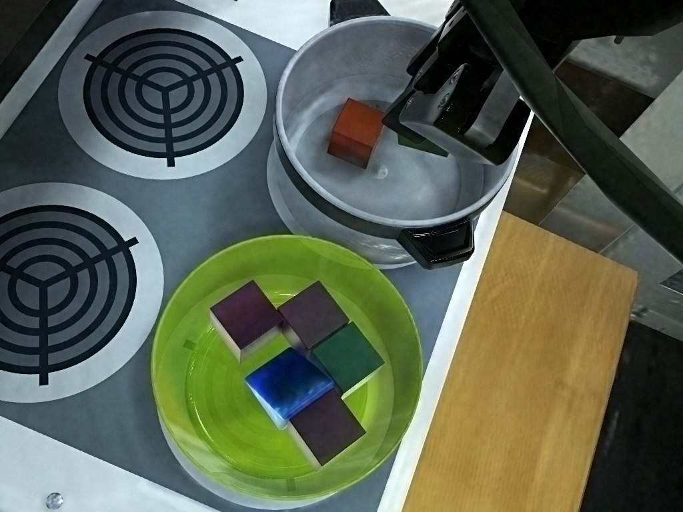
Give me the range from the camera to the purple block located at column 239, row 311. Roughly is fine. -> 13 inches
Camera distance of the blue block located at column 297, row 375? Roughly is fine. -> 13 inches
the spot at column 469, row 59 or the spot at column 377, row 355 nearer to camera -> the spot at column 469, row 59
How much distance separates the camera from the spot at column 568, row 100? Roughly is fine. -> 3 inches
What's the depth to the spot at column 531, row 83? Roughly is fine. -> 3 inches
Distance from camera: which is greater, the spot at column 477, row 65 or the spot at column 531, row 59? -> the spot at column 477, row 65
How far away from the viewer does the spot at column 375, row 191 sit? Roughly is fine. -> 16 inches
